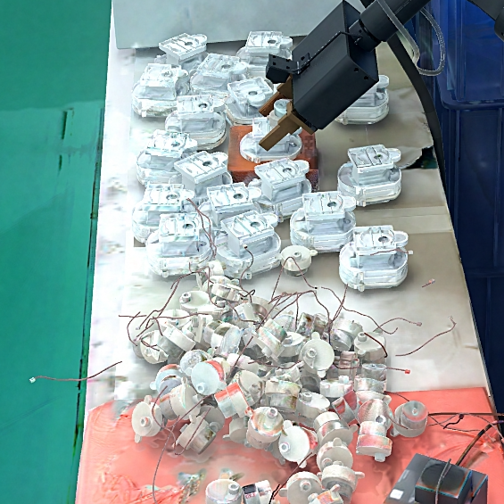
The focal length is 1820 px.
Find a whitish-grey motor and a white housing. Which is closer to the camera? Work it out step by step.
Whitish-grey motor: pixel (404, 416), depth: about 169.0 cm
White housing: pixel (190, 112), depth: about 213.5 cm
Comparison: 169.0 < 213.5
Closer to the camera: whitish-grey motor
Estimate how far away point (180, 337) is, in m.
1.749
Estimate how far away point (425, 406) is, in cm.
170.0
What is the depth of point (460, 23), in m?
2.490
